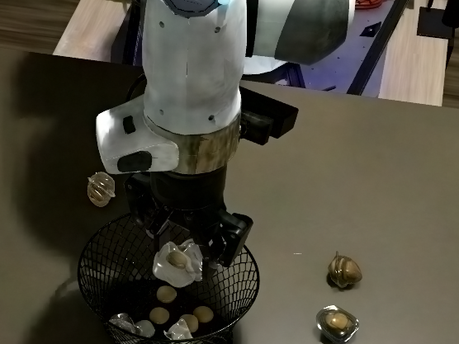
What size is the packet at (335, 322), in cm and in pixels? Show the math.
True size ≈ 4.6 cm
Edges: (322, 309), (351, 338)
Apparent size = √((351 - 322)² + (338 - 309)²) = 41 px
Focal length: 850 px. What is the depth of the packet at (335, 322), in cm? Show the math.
Depth = focal length × true size / apparent size = 850 × 4.6 / 41 = 95.4 cm
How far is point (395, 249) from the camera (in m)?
1.07
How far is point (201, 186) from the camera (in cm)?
80.0
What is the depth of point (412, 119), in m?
1.22
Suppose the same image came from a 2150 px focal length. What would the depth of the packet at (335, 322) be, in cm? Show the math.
Depth = focal length × true size / apparent size = 2150 × 4.6 / 41 = 241.2 cm
